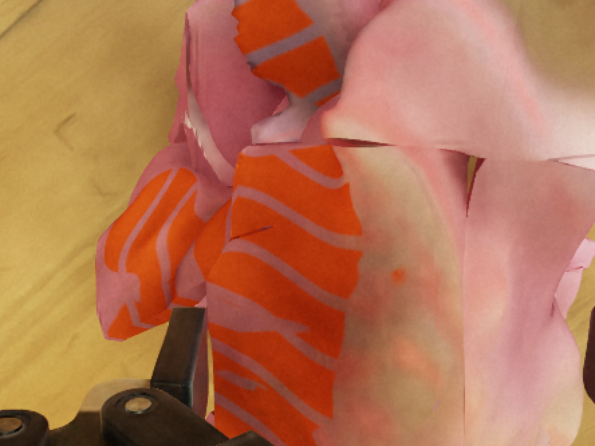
is the point at 331,66 behind the point at 162,410 depth-wise
(yes/no) yes
How far is the point at 331,66 located from the point at 311,214? Tell me briefly. I get 4.1 cm.
What's the depth of the point at 244,350 in this frame? Tell me briefly. Maybe 18.7 cm.
How far apart are the point at 559,122 and the point at 354,423 in real space, point to point? Tell me briefly. I get 10.6 cm.
